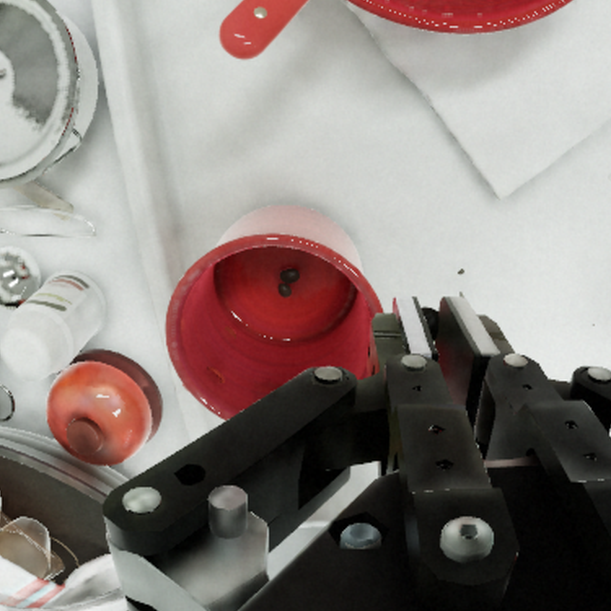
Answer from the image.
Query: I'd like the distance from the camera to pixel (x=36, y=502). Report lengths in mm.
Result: 389 mm
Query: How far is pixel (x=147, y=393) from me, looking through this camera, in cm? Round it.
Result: 34 cm
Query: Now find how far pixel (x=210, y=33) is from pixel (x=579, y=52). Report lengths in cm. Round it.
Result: 19 cm
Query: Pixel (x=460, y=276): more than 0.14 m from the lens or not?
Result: Yes
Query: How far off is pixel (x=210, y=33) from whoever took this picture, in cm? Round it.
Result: 27 cm
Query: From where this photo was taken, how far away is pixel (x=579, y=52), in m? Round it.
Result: 0.26 m
